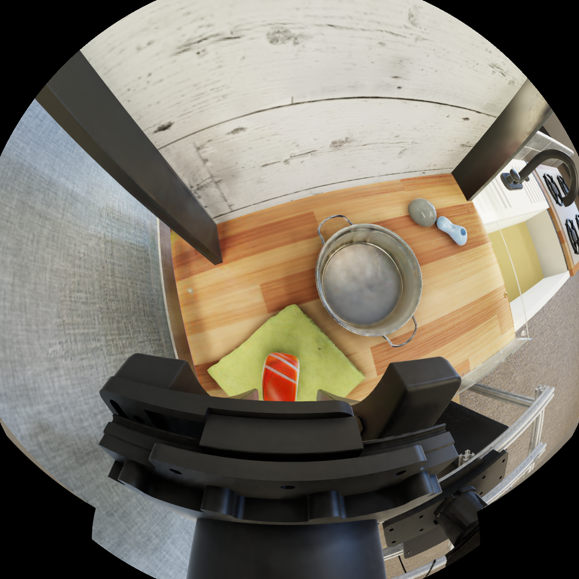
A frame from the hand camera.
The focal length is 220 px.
Question: What's the camera's distance to the silver metal vessel at (348, 278) in m? Digits only.
Answer: 0.202

Question: Say whether pixel (486, 239) is located less than 0.49m from the camera that shot this. True or false?
Answer: true

Question: What is the depth value of pixel (230, 248) in m? Digits only.
Answer: 0.214

Question: So is pixel (140, 203) further from the camera than 0.1m, would you say? True or false?
Answer: true

Question: For pixel (53, 282) and pixel (300, 314), whose distance to the camera is larger?
Answer: pixel (300, 314)

